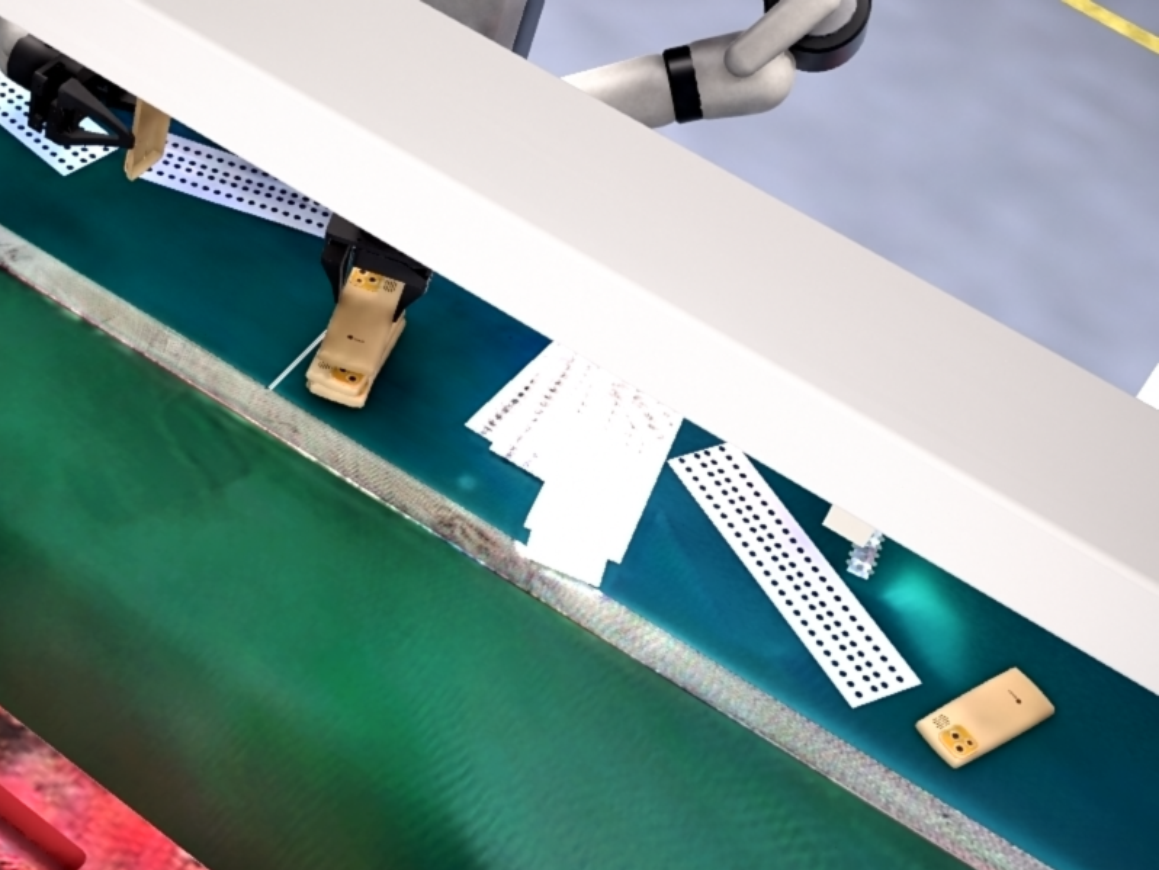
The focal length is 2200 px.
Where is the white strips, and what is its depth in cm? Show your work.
Pixel: (590, 516)
Opposite edges: (560, 469), (625, 491)
Size in pixels = sqrt((625 - 560)**2 + (491 - 469)**2) = 69 px
True size ~ 6.4 cm
Distance from the camera = focal length * true size / size in pixels = 2200 * 6.4 / 69 = 204.1 cm
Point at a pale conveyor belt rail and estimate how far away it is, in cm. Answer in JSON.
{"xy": [567, 594], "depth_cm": 193.8}
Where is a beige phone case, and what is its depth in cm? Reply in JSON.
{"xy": [137, 160], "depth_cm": 203.6}
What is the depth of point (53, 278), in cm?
206.6
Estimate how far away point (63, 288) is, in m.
2.060
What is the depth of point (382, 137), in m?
0.737
